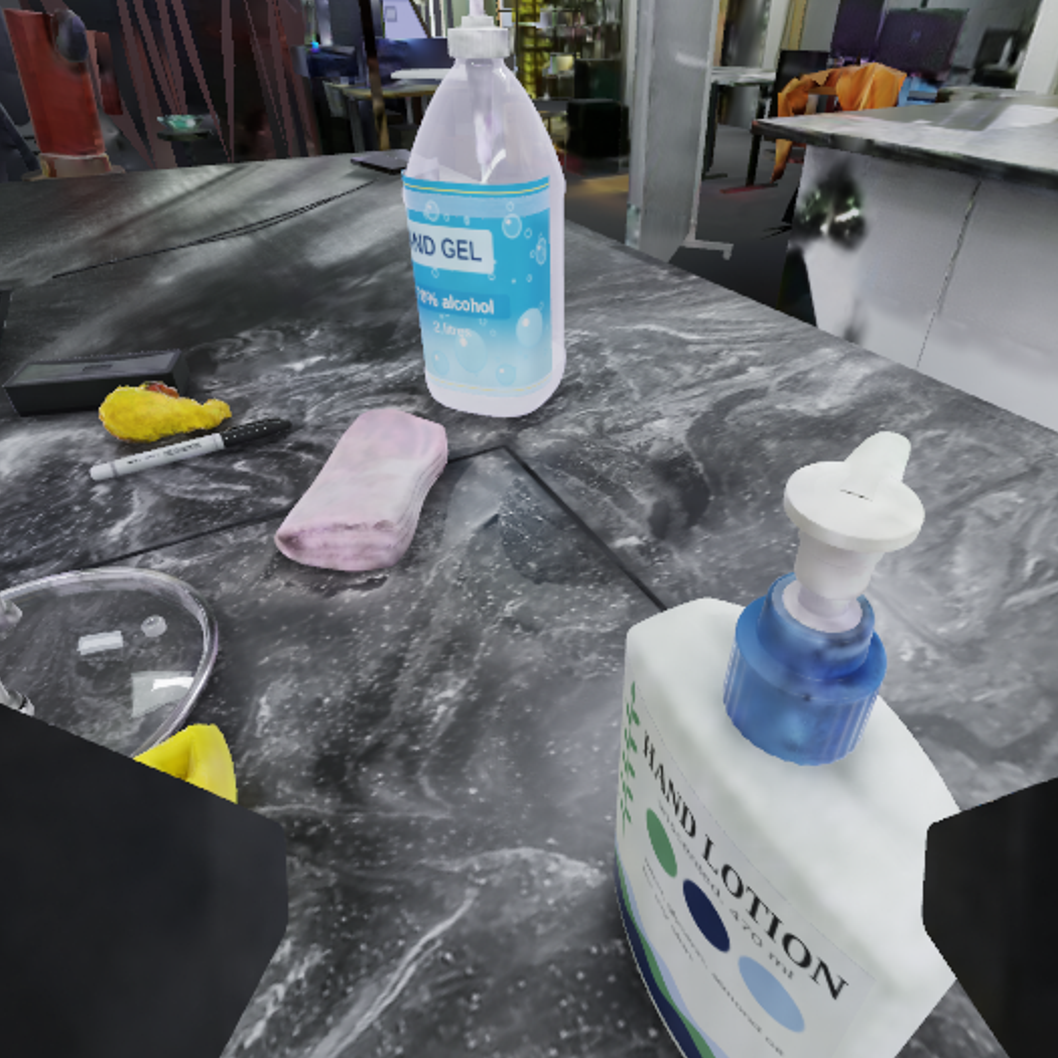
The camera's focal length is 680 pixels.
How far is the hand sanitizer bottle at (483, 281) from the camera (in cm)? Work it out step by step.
Actual size ≈ 24.5 cm
Edge pixels: (481, 58), (485, 414)
Size in the image = √((485 - 481)² + (414 - 58)²) = 356 px
Depth = focal length · actual size / size in the image = 680 · 24.5 / 356 = 46.8 cm
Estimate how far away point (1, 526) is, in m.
0.439
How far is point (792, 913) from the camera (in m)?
0.134
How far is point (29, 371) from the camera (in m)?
0.560
